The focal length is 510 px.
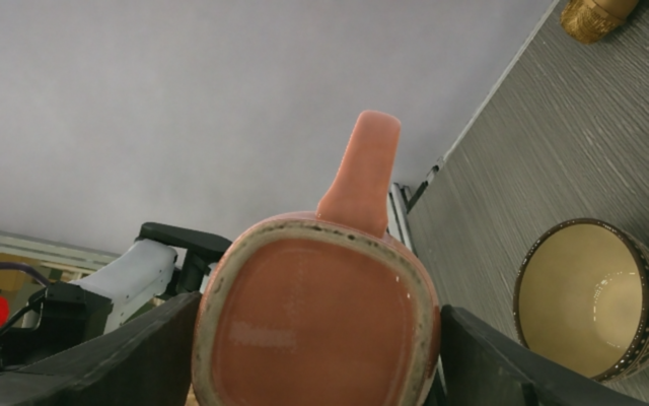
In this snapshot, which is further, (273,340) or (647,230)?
(647,230)

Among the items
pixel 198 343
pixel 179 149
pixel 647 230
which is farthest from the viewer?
pixel 179 149

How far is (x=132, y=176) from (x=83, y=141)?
0.268 feet

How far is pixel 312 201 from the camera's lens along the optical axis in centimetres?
81.3

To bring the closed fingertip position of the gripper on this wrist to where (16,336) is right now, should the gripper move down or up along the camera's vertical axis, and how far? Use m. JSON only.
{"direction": "down", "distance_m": 0.083}

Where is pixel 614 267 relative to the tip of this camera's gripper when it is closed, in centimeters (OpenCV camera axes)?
(21.4, 2.2, 23.4)

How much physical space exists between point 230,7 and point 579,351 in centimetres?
50.0

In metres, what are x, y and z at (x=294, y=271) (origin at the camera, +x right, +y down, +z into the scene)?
(-0.007, 0.015, 0.115)

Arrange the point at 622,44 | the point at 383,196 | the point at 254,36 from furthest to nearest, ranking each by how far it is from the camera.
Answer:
the point at 254,36, the point at 622,44, the point at 383,196

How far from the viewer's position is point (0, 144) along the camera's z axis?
0.70 m

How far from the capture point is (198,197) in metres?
0.79

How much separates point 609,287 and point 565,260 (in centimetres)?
3.5

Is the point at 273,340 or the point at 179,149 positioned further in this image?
the point at 179,149

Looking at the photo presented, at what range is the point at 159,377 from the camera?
114 mm

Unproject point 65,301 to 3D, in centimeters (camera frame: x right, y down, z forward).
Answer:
(-22.3, 8.5, 44.1)

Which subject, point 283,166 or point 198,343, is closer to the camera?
point 198,343

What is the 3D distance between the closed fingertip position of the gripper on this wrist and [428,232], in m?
0.54

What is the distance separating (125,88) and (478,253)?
47.8cm

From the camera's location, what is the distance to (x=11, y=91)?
649mm

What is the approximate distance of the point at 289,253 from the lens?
0.12 meters

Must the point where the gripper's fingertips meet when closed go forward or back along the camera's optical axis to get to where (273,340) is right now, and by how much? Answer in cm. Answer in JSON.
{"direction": "back", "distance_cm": 3.0}

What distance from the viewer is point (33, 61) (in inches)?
24.56

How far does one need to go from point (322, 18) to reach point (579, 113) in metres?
0.31

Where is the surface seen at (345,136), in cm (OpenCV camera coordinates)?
(3.0, -9.5, 73.3)

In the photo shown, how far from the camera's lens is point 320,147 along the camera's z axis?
74.3 cm

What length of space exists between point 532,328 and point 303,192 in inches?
18.30

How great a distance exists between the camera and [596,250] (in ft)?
1.24
